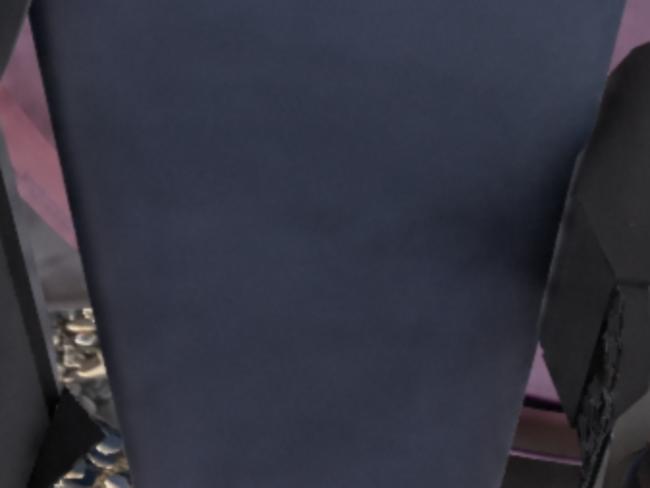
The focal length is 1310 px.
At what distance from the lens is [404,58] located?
10.8 centimetres

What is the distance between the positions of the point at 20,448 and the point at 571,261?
0.180 ft

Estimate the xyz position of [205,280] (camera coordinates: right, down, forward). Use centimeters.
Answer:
(-1.2, 0.4, 13.1)

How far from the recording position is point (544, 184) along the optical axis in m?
0.119

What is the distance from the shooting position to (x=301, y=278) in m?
0.130

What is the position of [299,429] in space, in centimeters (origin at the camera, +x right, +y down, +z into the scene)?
(-0.3, 2.2, 15.2)

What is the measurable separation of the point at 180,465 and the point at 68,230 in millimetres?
69

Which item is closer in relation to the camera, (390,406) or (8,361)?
(8,361)

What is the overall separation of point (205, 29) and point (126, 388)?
0.054 metres

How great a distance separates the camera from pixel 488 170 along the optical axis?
0.118m

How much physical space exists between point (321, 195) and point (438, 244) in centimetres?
1.3

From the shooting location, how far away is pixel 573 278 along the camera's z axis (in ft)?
0.372

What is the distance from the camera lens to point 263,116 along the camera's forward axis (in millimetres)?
113

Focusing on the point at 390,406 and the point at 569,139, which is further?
the point at 390,406

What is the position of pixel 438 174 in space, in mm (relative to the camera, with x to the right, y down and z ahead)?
(10, -6, 119)

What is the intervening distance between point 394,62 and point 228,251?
0.095 feet

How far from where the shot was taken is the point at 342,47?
0.352 ft

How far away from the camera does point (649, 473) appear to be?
0.084 metres

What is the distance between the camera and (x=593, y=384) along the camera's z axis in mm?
114

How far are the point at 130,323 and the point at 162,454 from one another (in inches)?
1.03
